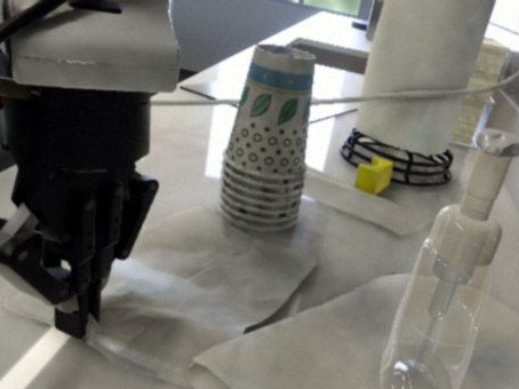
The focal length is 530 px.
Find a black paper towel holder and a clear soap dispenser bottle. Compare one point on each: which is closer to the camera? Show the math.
Black paper towel holder: at (351, 148), depth ≈ 77.3 cm
Clear soap dispenser bottle: at (421, 332), depth ≈ 31.9 cm
Comparison: 31.9 < 77.3
Answer: clear soap dispenser bottle
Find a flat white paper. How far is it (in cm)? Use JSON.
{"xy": [321, 182], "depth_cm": 66.8}
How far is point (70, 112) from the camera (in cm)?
25.8
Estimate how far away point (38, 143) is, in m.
0.264
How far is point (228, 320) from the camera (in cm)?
38.9
